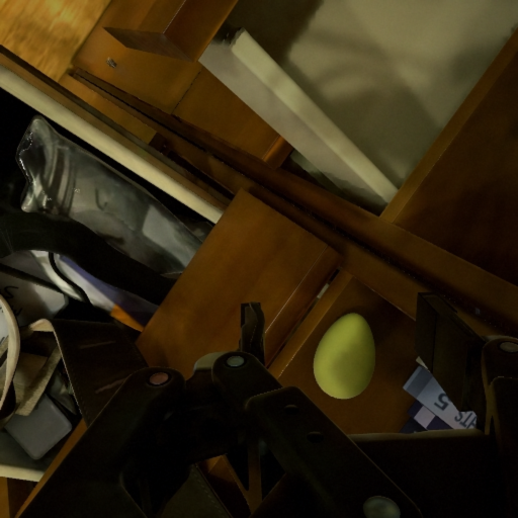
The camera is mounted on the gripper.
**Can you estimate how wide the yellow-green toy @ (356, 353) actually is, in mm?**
I'd estimate 36 mm.

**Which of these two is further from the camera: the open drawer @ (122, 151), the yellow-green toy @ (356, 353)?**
The open drawer is the more distant one.

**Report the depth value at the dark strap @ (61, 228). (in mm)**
346 mm or so.

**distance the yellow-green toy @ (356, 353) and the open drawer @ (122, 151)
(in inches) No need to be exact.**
About 9 in apart.

